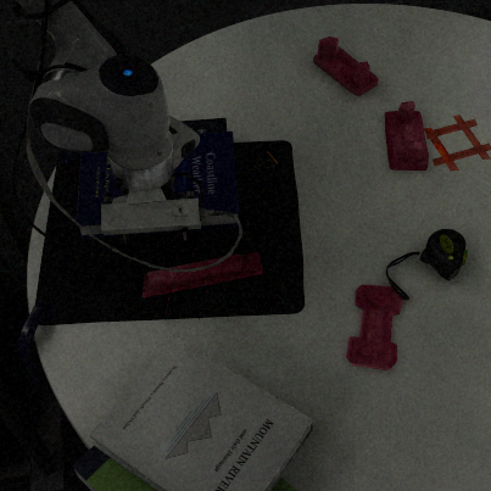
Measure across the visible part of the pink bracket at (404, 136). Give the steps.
True size ≈ 7.3 cm
Edges: (386, 139), (425, 134)
Size in the image = √((425 − 386)² + (139 − 134)²) = 39 px
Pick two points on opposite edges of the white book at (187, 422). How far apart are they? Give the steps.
True size ≈ 23.8 cm
Edges: (132, 385), (276, 484)
Size in the image = √((276 − 132)² + (484 − 385)²) = 175 px
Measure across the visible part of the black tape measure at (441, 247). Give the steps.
True size ≈ 7.1 cm
Edges: (429, 238), (464, 265)
Size in the image = √((464 − 429)² + (265 − 238)²) = 44 px
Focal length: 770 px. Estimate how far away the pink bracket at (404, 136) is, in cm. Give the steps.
Depth = focal length × true size ÷ size in the image = 770 × 7.3 ÷ 39 = 144.1 cm
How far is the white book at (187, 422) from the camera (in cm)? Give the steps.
Depth = focal length × true size ÷ size in the image = 770 × 23.8 ÷ 175 = 104.7 cm
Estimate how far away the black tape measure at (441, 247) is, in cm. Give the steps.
Depth = focal length × true size ÷ size in the image = 770 × 7.1 ÷ 44 = 124.2 cm
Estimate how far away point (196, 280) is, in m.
1.241
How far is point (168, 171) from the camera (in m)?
1.053
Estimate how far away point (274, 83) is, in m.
1.509
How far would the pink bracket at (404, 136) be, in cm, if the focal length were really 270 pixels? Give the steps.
Depth = focal length × true size ÷ size in the image = 270 × 7.3 ÷ 39 = 50.5 cm
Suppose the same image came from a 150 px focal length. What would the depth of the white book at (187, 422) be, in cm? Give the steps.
Depth = focal length × true size ÷ size in the image = 150 × 23.8 ÷ 175 = 20.4 cm
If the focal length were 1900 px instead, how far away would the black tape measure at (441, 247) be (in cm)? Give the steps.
Depth = focal length × true size ÷ size in the image = 1900 × 7.1 ÷ 44 = 306.6 cm
